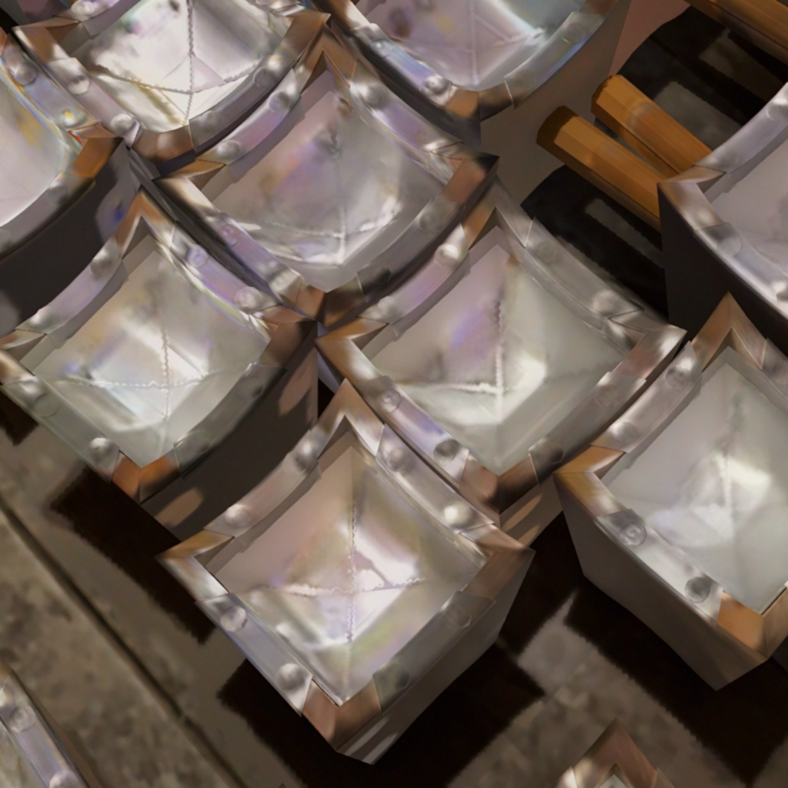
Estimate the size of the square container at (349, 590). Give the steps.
Real span ≈ 8.9 cm
Edges: (256, 668), (442, 480)
Span in pixels = sqrt((442 - 256)^2 + (668 - 480)^2) = 264 px
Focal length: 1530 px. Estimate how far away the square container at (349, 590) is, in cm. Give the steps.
Distance from the camera = focal length * real span / span in pixels = 1530 * 8.9 / 264 = 51.6 cm
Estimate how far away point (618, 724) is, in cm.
47.2
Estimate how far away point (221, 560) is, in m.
0.52
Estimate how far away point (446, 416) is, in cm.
54.9
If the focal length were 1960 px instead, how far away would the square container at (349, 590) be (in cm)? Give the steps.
Distance from the camera = focal length * real span / span in pixels = 1960 * 8.9 / 264 = 66.1 cm
